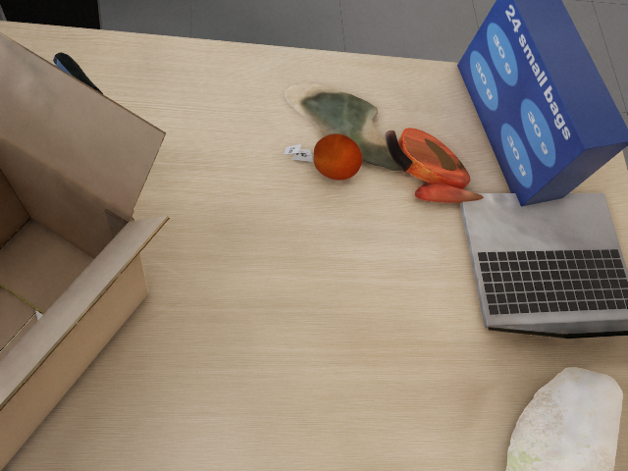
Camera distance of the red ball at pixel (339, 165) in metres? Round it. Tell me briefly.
Approximately 0.94 m.
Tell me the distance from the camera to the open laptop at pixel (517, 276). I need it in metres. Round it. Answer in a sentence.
The open laptop at pixel (517, 276) sits about 0.97 m away.
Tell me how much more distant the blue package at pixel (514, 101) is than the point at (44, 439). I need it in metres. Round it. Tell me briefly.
0.21 m farther.
